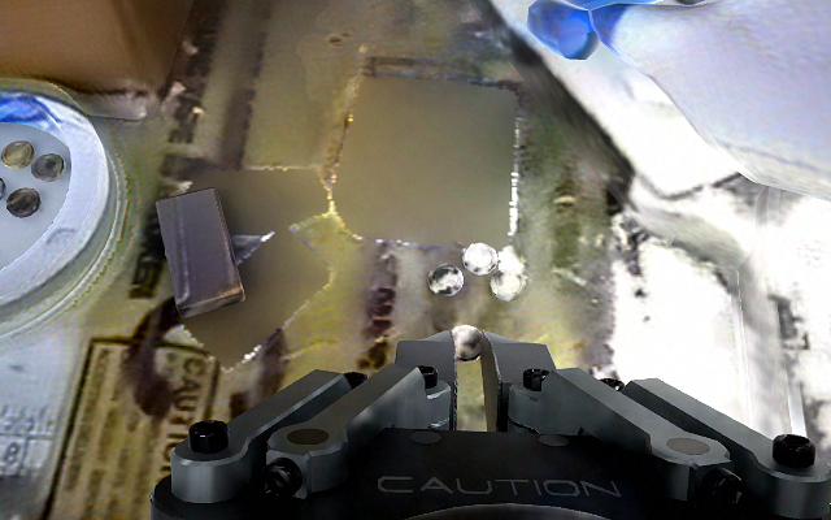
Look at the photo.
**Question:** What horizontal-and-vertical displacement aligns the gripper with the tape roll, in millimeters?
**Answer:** Shift it 117 mm to the left and 17 mm up.

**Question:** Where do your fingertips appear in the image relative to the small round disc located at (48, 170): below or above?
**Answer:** The fingertips appear below the small round disc located at (48, 170) in the image.

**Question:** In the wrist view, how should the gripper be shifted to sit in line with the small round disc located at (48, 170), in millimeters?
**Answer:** About 130 mm to the left and 39 mm up.

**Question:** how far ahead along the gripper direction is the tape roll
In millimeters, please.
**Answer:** The tape roll: 16 mm.

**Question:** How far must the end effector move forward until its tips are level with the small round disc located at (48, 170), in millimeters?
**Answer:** Approximately 54 mm.

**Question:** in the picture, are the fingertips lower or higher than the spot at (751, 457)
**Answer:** In the picture, the fingertips appear higher than the spot at (751, 457).

